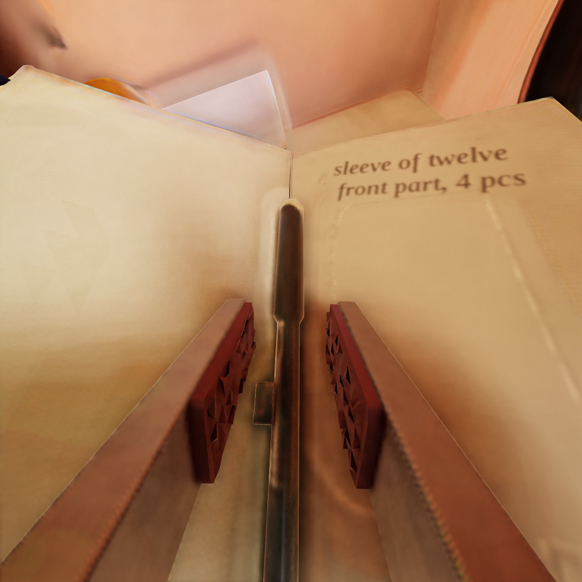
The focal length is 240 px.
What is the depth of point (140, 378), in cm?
7.8
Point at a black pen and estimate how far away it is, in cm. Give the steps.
Location: (284, 389)
Edge pixels: (255, 389), (299, 390)
Span in pixels = √((299 - 255)² + (390 - 389)²) = 44 px
True span ≈ 1.4 cm
Depth = focal length × true span / span in pixels = 240 × 1.4 / 44 = 7.6 cm
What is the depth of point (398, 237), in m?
0.105
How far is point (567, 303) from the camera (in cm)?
7.9
